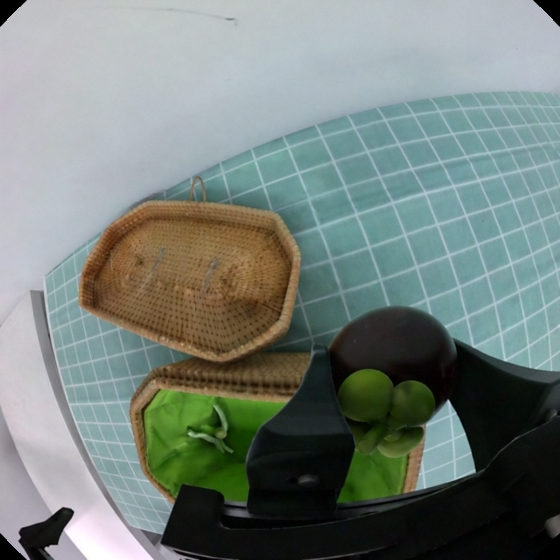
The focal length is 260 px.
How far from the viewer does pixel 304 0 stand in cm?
12.2

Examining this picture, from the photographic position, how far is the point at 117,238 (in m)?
0.315

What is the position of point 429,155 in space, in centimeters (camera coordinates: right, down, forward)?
(19.5, -16.3, 27.4)

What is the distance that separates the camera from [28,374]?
0.408 meters

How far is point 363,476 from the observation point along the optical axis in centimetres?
20.0

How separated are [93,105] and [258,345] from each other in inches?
10.47

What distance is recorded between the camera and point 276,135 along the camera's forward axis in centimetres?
30.8

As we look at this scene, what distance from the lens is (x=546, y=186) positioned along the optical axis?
9.04 inches

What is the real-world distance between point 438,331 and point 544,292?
1.087 ft

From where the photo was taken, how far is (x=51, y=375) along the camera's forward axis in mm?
394

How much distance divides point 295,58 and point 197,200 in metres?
0.219

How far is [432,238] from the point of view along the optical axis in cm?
26.7

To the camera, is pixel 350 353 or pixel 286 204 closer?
pixel 350 353

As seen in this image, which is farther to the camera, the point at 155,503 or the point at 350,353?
the point at 155,503

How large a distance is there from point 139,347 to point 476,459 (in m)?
0.392

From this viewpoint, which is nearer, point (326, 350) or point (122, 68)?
point (326, 350)

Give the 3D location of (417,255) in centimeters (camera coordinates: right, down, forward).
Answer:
(15.8, -2.9, 27.0)

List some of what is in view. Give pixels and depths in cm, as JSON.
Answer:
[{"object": "brown wicker basket lid", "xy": [173, 262], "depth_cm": 28.4}]
